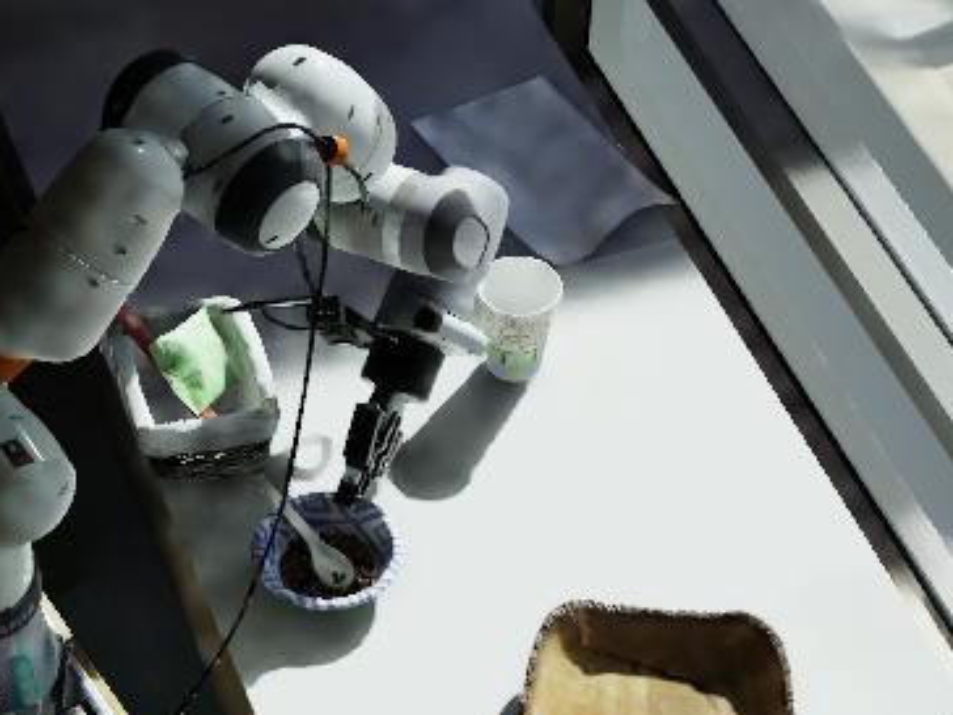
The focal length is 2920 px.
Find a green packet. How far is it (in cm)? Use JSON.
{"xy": [187, 360], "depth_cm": 298.8}
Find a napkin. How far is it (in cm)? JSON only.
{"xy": [535, 153], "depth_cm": 331.1}
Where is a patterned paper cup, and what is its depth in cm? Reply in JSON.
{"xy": [514, 294], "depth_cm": 307.5}
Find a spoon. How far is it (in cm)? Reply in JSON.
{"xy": [325, 559], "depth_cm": 291.1}
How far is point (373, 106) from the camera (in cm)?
260.4
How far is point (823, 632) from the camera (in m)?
2.853
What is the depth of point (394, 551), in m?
2.885
